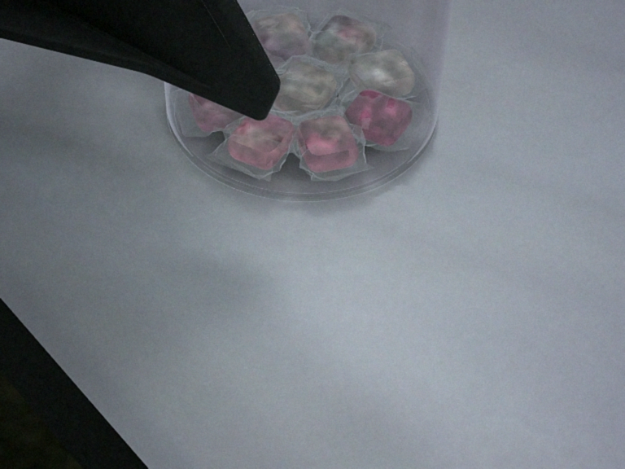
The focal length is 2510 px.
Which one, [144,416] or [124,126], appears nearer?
[144,416]

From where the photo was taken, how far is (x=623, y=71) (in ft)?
2.046

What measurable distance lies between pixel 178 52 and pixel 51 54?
0.259 ft

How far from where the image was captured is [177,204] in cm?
58.4

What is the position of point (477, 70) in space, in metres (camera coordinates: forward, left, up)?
(0.622, -0.041, 0.041)

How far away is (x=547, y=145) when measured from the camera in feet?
1.977

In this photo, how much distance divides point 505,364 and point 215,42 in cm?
9.5

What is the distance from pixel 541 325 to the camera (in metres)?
0.559

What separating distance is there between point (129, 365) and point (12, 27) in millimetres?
78

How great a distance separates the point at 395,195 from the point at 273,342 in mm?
56

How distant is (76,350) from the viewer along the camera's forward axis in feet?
1.804

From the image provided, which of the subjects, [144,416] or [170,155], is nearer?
[144,416]

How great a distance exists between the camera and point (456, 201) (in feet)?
1.927

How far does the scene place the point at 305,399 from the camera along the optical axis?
0.541 meters

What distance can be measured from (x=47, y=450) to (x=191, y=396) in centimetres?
106.0

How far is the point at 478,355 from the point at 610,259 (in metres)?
0.044

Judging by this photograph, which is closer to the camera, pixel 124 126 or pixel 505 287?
pixel 505 287

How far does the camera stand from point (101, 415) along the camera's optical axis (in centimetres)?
53.7

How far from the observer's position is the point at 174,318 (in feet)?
1.829

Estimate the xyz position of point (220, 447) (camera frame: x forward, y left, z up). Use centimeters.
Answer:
(53.0, 2.0, -4.5)

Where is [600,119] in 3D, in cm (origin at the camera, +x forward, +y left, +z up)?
(61.0, -7.0, 2.8)
